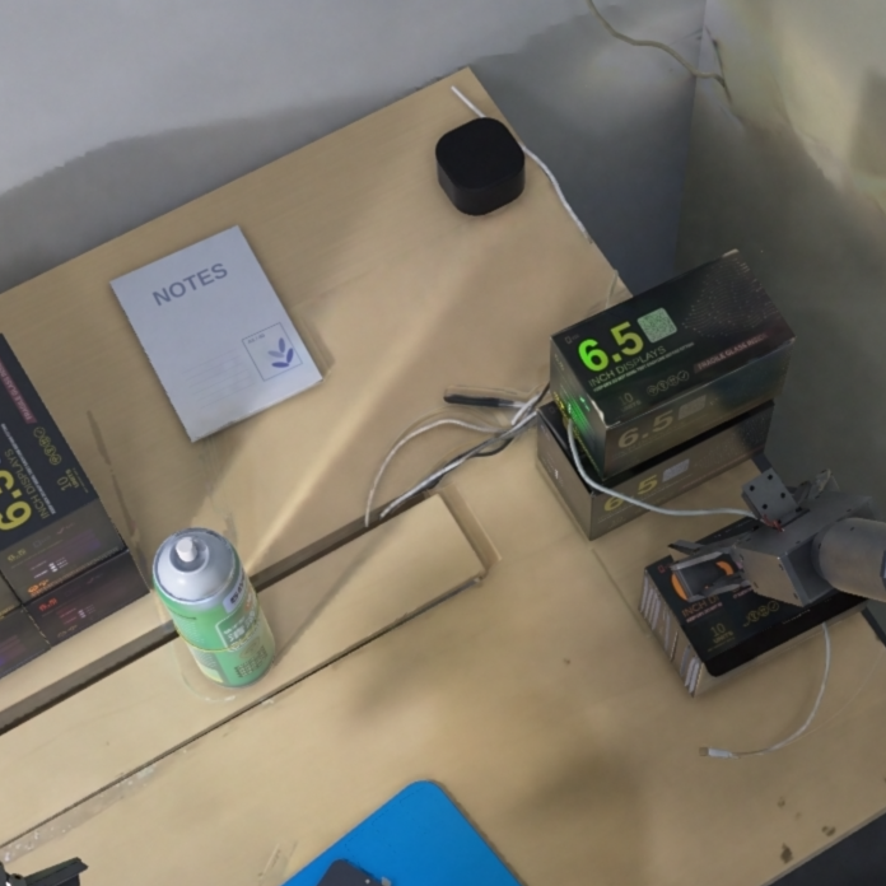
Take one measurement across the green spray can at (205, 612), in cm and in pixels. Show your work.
Physical size ≈ 6.8 cm
Opposite edges: (175, 628), (254, 588)
Size in pixels = √((254 - 175)² + (628 - 588)²) = 89 px
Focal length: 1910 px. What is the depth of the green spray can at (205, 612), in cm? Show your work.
Distance = focal length × physical size / size in pixels = 1910 × 6.8 / 89 = 145.9 cm
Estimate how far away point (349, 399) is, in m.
1.721
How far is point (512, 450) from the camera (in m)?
1.701
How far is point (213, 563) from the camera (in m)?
1.410
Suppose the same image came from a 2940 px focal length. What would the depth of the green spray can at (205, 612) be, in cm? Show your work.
Distance = focal length × physical size / size in pixels = 2940 × 6.8 / 89 = 224.6 cm
